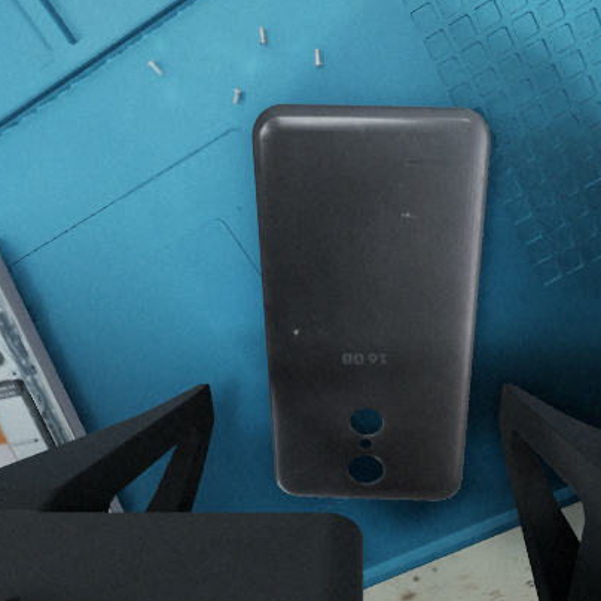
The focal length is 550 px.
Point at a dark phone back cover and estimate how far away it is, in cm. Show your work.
Location: (414, 194)
Endpoints: (263, 298), (477, 305)
Size in the image = √((477 - 263)² + (305 - 298)²) = 214 px
Real size ≈ 7.0 cm
Distance = focal length · real size / size in the image = 550 · 7.0 / 214 = 18.0 cm
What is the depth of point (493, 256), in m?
0.178
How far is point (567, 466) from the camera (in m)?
0.116
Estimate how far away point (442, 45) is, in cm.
15.7
